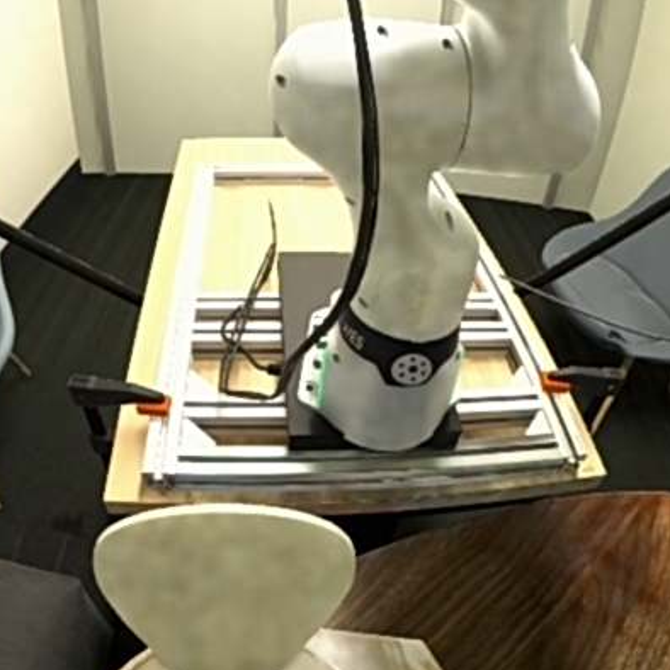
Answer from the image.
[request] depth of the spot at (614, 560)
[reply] 261 mm
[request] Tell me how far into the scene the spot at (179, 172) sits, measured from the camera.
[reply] 1092 mm
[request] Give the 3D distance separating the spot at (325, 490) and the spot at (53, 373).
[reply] 1394 mm
